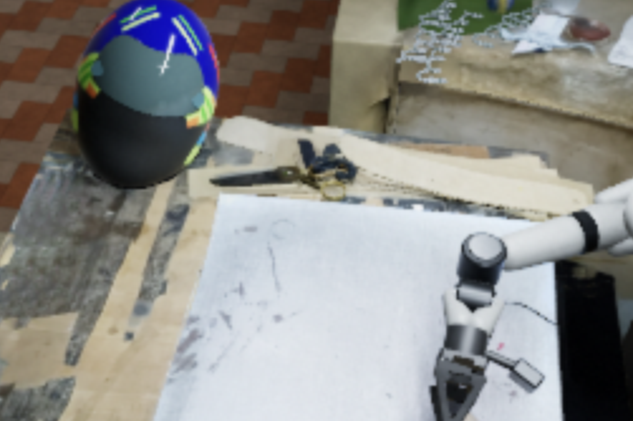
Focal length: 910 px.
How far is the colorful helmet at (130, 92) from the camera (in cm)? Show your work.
Real span ~ 24.5 cm
Edge pixels: (73, 92), (216, 92)
Span in the image = 216 - 73 = 143 px
Distance from the camera = focal length * real span / span in the image = 910 * 24.5 / 143 = 155.9 cm
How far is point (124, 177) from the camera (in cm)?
158.4
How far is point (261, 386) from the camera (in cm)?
133.4
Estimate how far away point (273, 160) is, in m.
1.691
